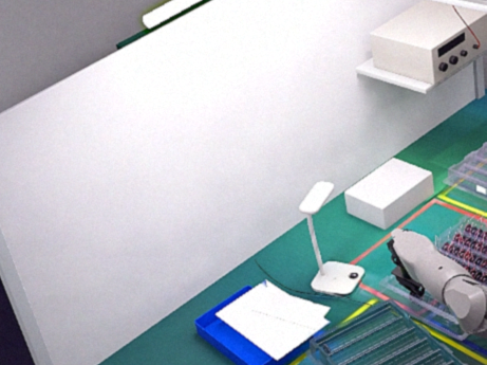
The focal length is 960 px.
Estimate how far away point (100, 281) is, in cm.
281.4
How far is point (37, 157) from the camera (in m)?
2.554
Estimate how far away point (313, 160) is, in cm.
322.0
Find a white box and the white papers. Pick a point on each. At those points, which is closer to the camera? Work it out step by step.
White box: at (400, 192), depth ≈ 313.5 cm
White papers: at (268, 332), depth ≈ 277.4 cm
Depths: 277.4 < 313.5
Closer to the camera: white papers
